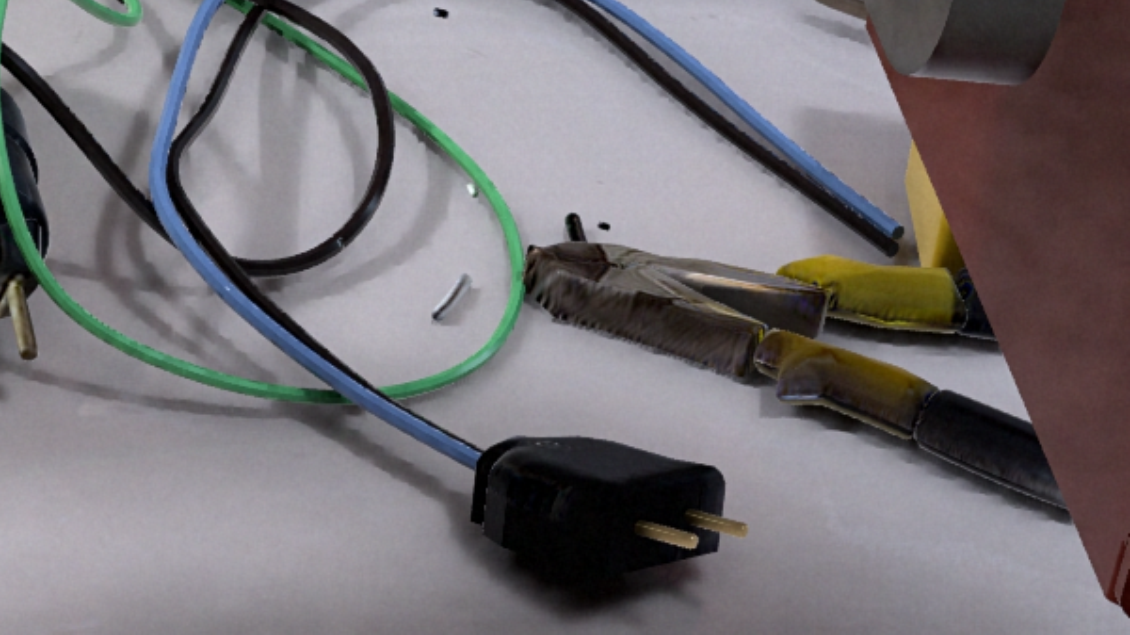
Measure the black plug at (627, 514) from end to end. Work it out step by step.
True span ~ 5.0 cm
Opposite edges: (474, 477), (718, 537)
Span in pixels = sqrt((718 - 474)**2 + (537 - 477)**2) = 251 px
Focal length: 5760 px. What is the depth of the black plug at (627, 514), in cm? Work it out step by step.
Depth = focal length * true span / span in pixels = 5760 * 5.0 / 251 = 114.7 cm
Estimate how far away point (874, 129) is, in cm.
133.0
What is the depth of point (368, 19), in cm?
133.2
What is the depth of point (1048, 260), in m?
0.824
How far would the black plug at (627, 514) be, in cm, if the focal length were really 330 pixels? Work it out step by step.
Depth = focal length * true span / span in pixels = 330 * 5.0 / 251 = 6.6 cm
